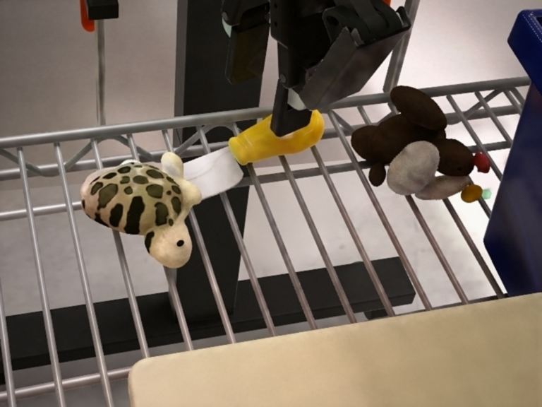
| estimated depth of the spotted turtle toy at (171, 201) (inches) | 17 |
| the spot at (446, 396) depth estimate (inches) | 11 |
| the spot at (400, 206) vs the spot at (91, 208) closest | spot at (91, 208) |
| the dark brown plush toy at (425, 125) camera distance (inches) | 18 |
| range the dark brown plush toy at (425, 125) to the spotted turtle toy at (171, 201) (inches) | 6 |
| lens-to-spot at (498, 361) distance (inches) | 11 |
| range to the spot at (421, 248) (inches) | 56 |
